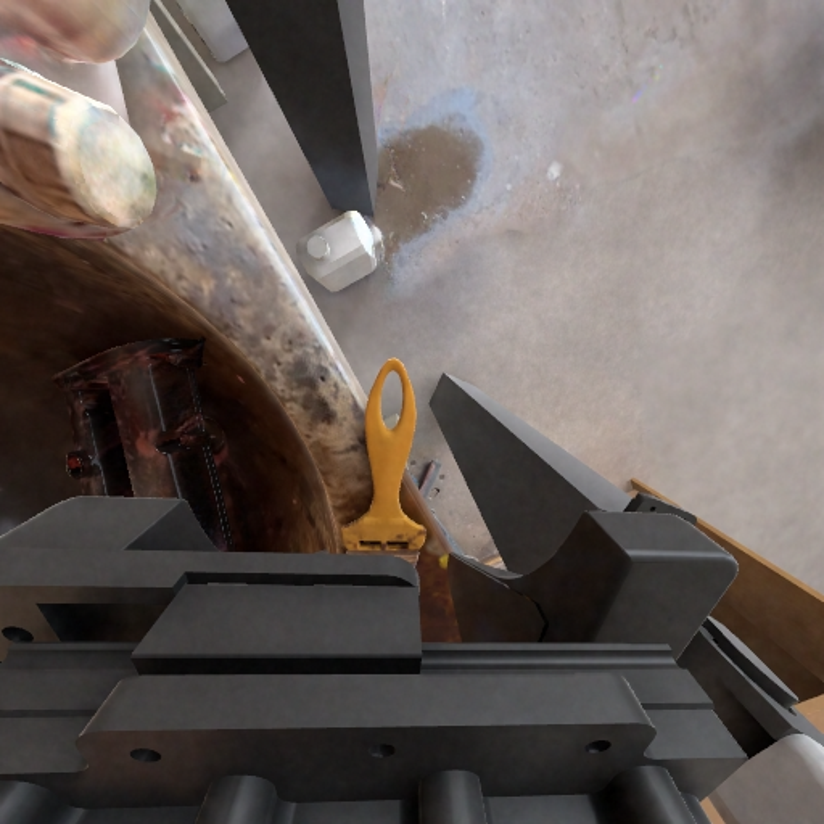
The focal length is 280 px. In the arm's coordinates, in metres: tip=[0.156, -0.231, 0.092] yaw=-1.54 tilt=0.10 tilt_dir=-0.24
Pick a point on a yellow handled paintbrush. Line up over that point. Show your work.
Yellow handled paintbrush: pixel (369, 527)
Going straight down, the gripper lands at: (390, 476)
Error right in the image ≈ -0.017 m
Error up in the image ≈ -0.052 m
Image right, in the arm's axes = (cos(yaw), sin(yaw)) = (cos(-1.54), sin(-1.54)) = (0.031, -1.000)
Image up, in the arm's axes = (-sin(yaw), cos(yaw)) = (1.000, 0.031)
Move = error right × image right + error up × image up = -0.017 × (0.031, -1.000) + (-0.052) × (1.000, 0.031) = (-0.053, 0.015) m
Target = tip + move = (0.156, -0.231) + (-0.053, 0.015) = (0.103, -0.216) m
Distance to move = √((-0.053)² + 0.015²) = 0.055 m
Already lined up (within 0.02 m)? 0.055 ≥ 0.02, so no
